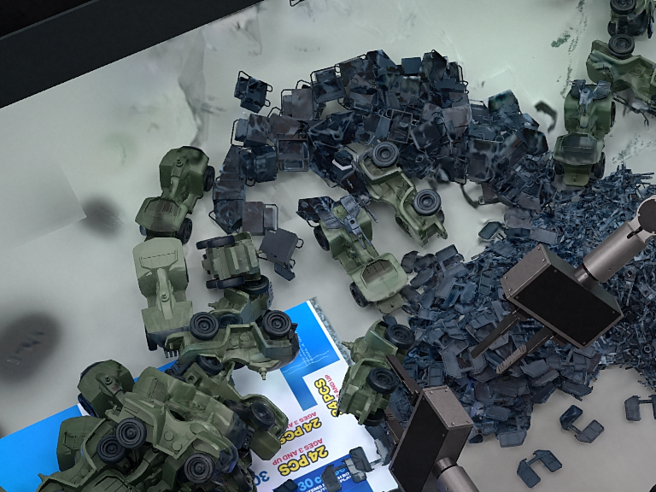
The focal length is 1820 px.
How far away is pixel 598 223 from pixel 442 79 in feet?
1.345

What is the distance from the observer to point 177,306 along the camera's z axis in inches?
110.40

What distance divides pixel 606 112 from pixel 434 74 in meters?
0.312

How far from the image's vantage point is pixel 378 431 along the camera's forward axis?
2.801 meters

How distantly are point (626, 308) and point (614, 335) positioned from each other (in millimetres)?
46

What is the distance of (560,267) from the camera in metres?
2.435

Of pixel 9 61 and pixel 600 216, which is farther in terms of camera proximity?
pixel 9 61

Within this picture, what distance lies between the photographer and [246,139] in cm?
304.6

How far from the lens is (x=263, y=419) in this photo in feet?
8.792

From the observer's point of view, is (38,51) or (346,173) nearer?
(346,173)

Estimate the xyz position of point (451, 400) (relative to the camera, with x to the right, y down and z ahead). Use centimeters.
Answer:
(17.1, 21.4, 252.1)

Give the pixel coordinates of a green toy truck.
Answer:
[379, 383]

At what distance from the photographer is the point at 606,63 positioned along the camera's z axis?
3107mm

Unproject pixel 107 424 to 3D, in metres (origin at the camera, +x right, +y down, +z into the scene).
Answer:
(-0.326, 0.263, 2.688)

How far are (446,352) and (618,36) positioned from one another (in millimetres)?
689

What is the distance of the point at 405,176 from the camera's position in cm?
297.9

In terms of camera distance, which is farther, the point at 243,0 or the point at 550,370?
the point at 243,0

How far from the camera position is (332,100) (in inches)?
121.12
